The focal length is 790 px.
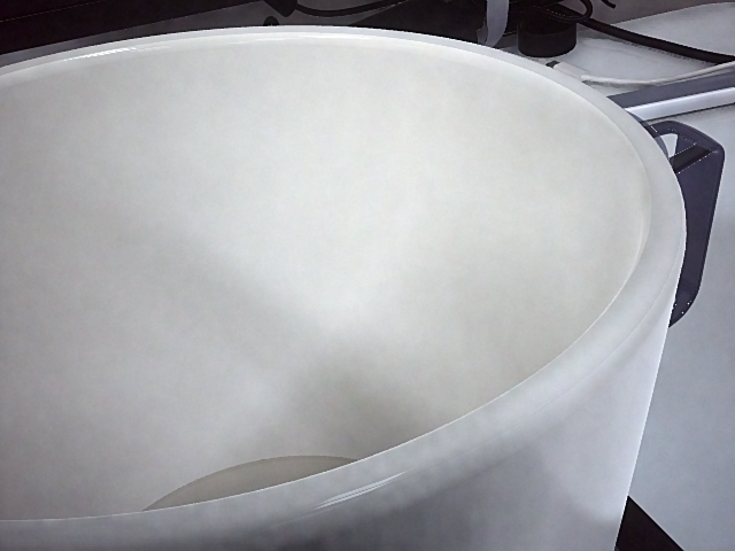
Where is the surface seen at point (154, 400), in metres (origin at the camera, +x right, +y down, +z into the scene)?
(-0.034, 0.020, 0.125)

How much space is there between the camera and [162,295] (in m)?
0.118

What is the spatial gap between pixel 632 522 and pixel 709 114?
370 millimetres

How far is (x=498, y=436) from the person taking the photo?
4.1 cm

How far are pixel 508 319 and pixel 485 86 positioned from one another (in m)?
0.030

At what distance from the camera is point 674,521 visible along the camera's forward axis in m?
0.238

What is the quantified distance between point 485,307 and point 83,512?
0.227 feet

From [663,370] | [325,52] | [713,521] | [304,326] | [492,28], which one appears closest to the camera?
[325,52]

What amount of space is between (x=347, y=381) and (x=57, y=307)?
0.047m

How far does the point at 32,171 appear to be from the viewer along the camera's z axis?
100 mm

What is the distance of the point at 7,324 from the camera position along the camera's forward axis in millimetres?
103

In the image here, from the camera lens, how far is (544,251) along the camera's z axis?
0.091 metres

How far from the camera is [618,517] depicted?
2.51 inches

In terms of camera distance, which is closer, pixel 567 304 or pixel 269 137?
pixel 567 304

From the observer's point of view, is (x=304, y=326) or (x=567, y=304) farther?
(x=304, y=326)

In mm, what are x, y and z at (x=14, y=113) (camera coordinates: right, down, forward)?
(-43, -20, 96)

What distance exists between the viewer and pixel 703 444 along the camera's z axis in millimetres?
257
